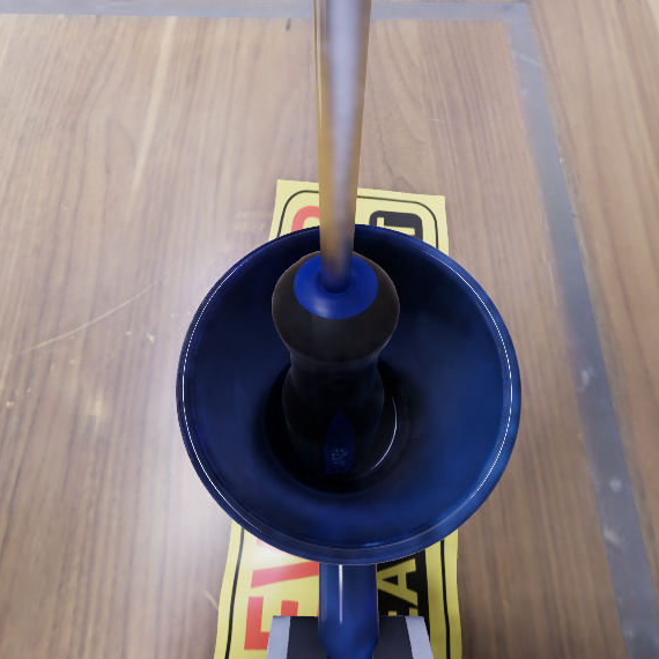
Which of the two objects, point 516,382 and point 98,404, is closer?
point 516,382

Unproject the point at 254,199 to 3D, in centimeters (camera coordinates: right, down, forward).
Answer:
(-4.4, -7.6, 23.8)

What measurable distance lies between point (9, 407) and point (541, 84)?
363mm

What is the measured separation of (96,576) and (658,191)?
0.357 metres

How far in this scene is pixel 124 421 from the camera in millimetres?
195

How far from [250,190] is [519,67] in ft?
0.650

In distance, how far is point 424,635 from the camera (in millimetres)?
98

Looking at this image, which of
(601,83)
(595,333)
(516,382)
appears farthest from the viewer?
(601,83)

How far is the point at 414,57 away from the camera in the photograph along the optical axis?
276 mm

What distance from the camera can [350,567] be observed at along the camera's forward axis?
0.099 meters

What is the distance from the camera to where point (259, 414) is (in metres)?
0.168

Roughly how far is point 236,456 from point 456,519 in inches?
2.35

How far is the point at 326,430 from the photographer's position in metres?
0.118

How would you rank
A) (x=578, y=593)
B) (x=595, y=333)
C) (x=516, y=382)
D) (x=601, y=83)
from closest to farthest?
(x=516, y=382) → (x=578, y=593) → (x=595, y=333) → (x=601, y=83)

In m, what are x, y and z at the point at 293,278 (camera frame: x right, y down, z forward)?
(-0.008, -0.011, 0.084)

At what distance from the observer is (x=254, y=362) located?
5.78 inches

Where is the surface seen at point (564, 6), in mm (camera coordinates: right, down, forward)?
(166, -228, 292)

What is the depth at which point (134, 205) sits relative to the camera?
0.236m

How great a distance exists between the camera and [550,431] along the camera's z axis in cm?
19.4

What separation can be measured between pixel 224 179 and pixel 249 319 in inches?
5.98

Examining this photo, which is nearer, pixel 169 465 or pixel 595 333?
pixel 169 465

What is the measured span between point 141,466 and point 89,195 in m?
0.160

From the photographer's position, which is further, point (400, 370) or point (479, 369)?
point (400, 370)
